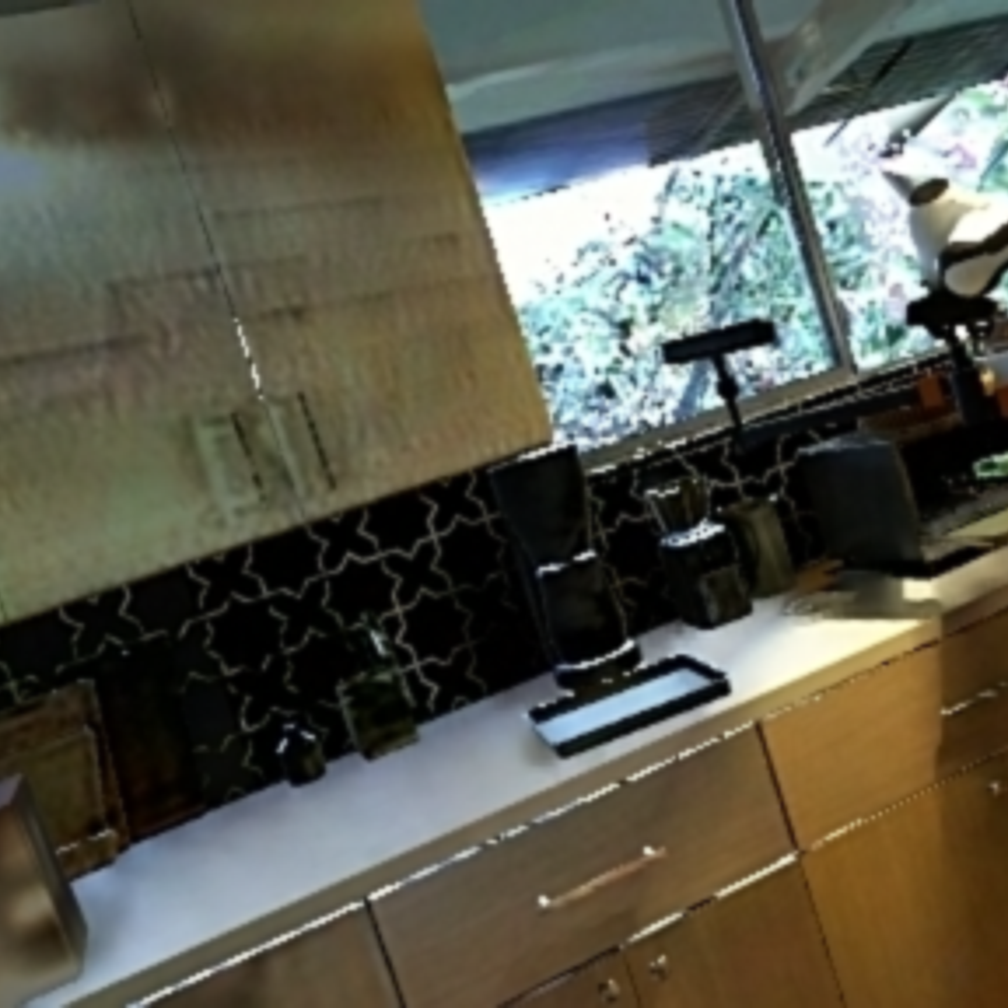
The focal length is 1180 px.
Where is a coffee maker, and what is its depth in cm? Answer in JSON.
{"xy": [551, 530], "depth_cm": 206.4}
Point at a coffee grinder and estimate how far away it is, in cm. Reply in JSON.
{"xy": [698, 551], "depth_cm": 219.8}
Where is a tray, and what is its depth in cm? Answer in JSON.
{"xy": [589, 708], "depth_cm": 193.6}
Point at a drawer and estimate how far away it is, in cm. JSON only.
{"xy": [859, 757], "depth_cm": 178.9}
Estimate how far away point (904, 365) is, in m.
2.60
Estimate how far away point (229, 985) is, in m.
1.46
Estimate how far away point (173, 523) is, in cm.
174.5
